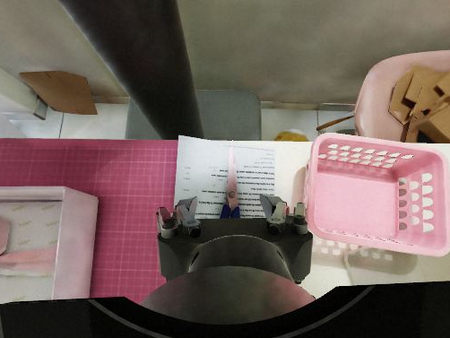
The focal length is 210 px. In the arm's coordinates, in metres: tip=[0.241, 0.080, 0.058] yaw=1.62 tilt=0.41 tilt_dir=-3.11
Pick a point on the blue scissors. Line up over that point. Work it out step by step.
Blue scissors: pixel (233, 188)
Spot straight below the gripper: (227, 201)
Gap right in the image ≈ 0.010 m
Gap up in the image ≈ 0.018 m
Image right, in the arm's axes = (cos(yaw), sin(yaw)) = (cos(1.62), sin(1.62)) = (-0.049, 0.999)
Image up, in the arm's axes = (-sin(yaw), cos(yaw)) = (-0.999, -0.049)
Move = gap right × image right + gap up × image up = 0.010 × (-0.049, 0.999) + 0.018 × (-0.999, -0.049) = (-0.018, 0.009) m
Goal = tip + move = (0.241, 0.080) + (-0.018, 0.009) = (0.223, 0.089) m
Length of the move = √((-0.018)² + 0.009²) = 0.02012 m
Lined up before the move (within 0.02 m)? 0.02012 ≥ 0.02, so no
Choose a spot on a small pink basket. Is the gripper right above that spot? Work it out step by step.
Small pink basket: pixel (344, 189)
Spot straight below the gripper: (227, 201)
Gap right in the image ≈ 0.171 m
Gap up in the image ≈ 0.013 m
Image right, in the arm's axes = (cos(yaw), sin(yaw)) = (cos(1.62), sin(1.62)) = (-0.049, 0.999)
Image up, in the arm's axes = (-sin(yaw), cos(yaw)) = (-0.999, -0.049)
Move = gap right × image right + gap up × image up = 0.171 × (-0.049, 0.999) + 0.013 × (-0.999, -0.049) = (-0.021, 0.170) m
Goal = tip + move = (0.241, 0.080) + (-0.021, 0.170) = (0.220, 0.250) m
Length of the move = √((-0.021)² + 0.170²) = 0.171 m
Lined up (within 0.02 m)? 0.171 ≥ 0.02, so no
